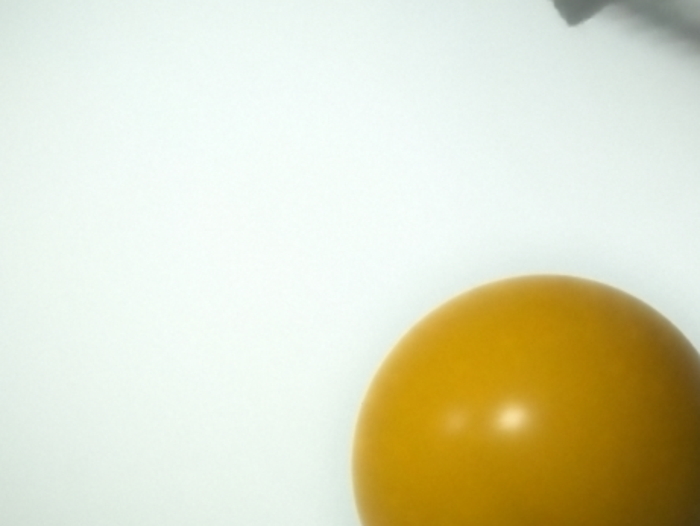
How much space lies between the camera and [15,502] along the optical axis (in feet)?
1.41

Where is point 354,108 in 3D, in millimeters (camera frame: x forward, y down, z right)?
(425, -29, 1)

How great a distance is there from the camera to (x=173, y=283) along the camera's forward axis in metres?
0.43

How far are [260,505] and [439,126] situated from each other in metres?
0.08

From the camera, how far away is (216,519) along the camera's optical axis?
0.41m

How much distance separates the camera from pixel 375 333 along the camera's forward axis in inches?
16.28

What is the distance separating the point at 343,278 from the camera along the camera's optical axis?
0.42 m

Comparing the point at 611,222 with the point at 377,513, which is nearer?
the point at 377,513

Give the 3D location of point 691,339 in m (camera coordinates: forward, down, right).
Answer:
(0.396, 0.013, 0.059)

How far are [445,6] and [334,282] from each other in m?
0.06

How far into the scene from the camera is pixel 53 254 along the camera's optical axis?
0.44 metres

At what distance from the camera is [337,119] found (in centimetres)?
42.5

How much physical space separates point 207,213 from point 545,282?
0.294 ft

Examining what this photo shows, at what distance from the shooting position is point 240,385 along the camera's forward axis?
0.42 m

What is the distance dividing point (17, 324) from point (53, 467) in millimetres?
29

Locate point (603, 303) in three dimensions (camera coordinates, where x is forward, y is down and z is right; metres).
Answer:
(0.356, 0.006, 0.039)

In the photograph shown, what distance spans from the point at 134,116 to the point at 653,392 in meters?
0.14

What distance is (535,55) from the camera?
416 millimetres

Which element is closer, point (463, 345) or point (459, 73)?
point (463, 345)

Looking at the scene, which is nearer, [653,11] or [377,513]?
[377,513]
